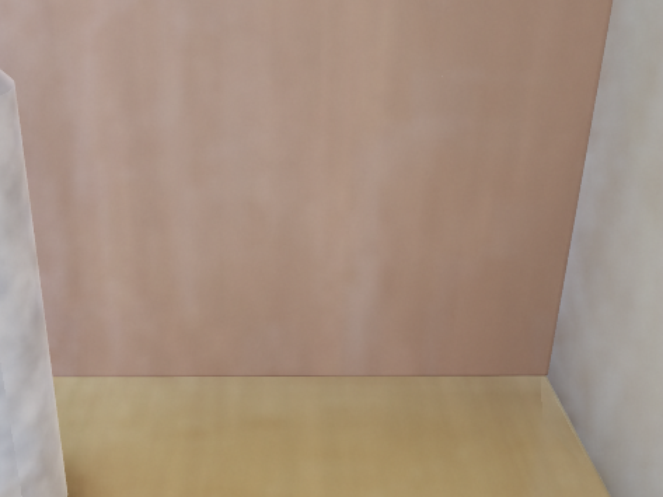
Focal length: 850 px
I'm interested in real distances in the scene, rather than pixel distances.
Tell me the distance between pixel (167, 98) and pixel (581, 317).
16.6 centimetres.
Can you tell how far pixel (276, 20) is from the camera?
28.0 centimetres.
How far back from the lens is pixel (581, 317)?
31.0 centimetres.
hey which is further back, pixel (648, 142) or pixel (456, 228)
Pixel (456, 228).
